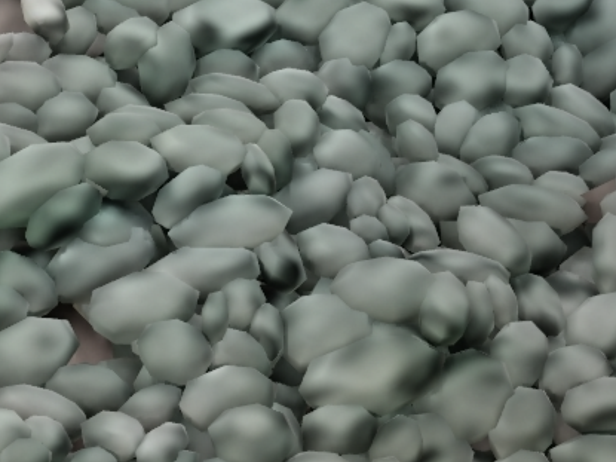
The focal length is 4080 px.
Measure how far the spot at <370, 421> and the spot at <178, 82> are from each other. Report lengths in meters. Use a full sentence. -> The distance from the spot at <370, 421> to the spot at <178, 82> is 0.046 metres.
Measure how far the spot at <493, 119> and the spot at <122, 444> are from each other. Report lengths in meters. Use a full sentence. -> The distance from the spot at <493, 119> to the spot at <122, 444> is 0.059 metres.
Measure how far the spot at <327, 55> and the spot at <248, 266> are from each other. Report lengths in meters. Use a full sentence. -> The distance from the spot at <327, 55> to the spot at <248, 266> is 0.036 metres.
I'd like the distance from the camera to the spot at <542, 52>. Report lengths in meters. Use a full sentence. -> The distance from the camera to the spot at <542, 52> comes out to 0.403 metres.
The spot at <248, 266> — depth, in meters? Use a full sentence. -> The camera is separated from the spot at <248, 266> by 0.371 metres.
depth from camera for the spot at <370, 421>
Report lengths in meters. Use a full sentence. -> In this image, the depth of the spot at <370, 421> is roughly 0.365 metres.
How far away does the spot at <122, 444> sit from the point where this was shot, in meters? Use a full sentence. -> In camera coordinates, the spot at <122, 444> has a depth of 0.358 metres.
I want to know how far the spot at <327, 55> is from the camera. Report lengths in meters. Use a full sentence. -> Along the camera's viewing axis, the spot at <327, 55> is 0.400 metres out.
